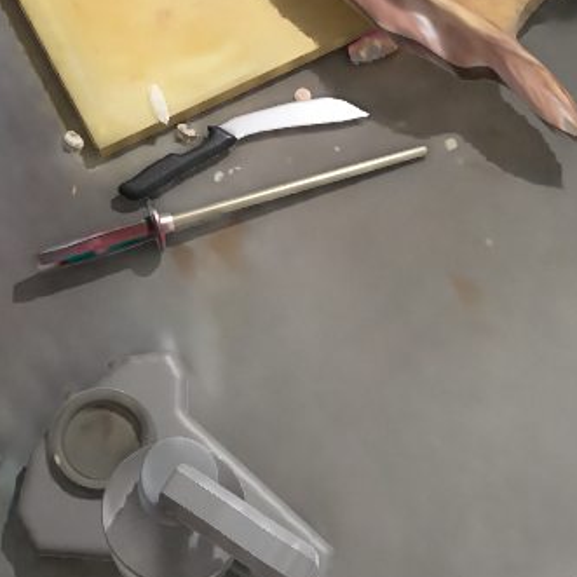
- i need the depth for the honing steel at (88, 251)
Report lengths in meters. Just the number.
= 1.007
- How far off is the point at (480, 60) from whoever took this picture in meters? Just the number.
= 1.049
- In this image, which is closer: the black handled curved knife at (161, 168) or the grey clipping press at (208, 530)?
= grey clipping press
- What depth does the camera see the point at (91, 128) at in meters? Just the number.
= 1.062
